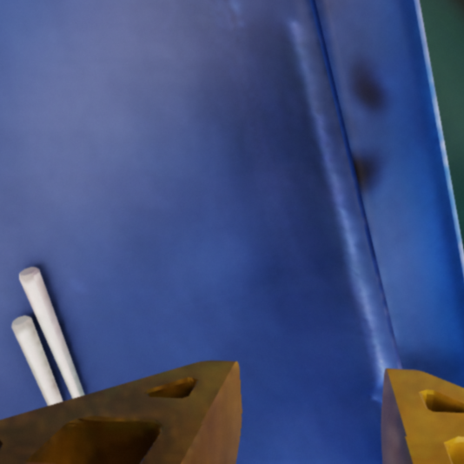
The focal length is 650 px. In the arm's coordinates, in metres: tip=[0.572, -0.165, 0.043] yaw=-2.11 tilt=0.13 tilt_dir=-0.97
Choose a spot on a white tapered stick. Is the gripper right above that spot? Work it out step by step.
White tapered stick: at (36, 349)
Where the gripper would land: (307, 184)
Offset right in the picture ~ -0.079 m
Offset up in the picture ~ -0.051 m
Picture right, in the arm's axes = (cos(yaw), sin(yaw)) = (cos(-2.11), sin(-2.11)) = (-0.513, -0.858)
Picture up, in the arm's axes = (-sin(yaw), cos(yaw)) = (0.858, -0.513)
Move = offset right * picture right + offset up * picture up = -0.079 * (-0.513, -0.858) + (-0.051) * (0.858, -0.513) = (-0.003, 0.094) m
Goal = tip + move = (0.572, -0.165) + (-0.003, 0.094) = (0.569, -0.071) m
Length of the move = sqrt((-0.003)**2 + 0.094**2) = 0.094 m
Lined up (within 0.02 m)? 0.094 >= 0.02, so no
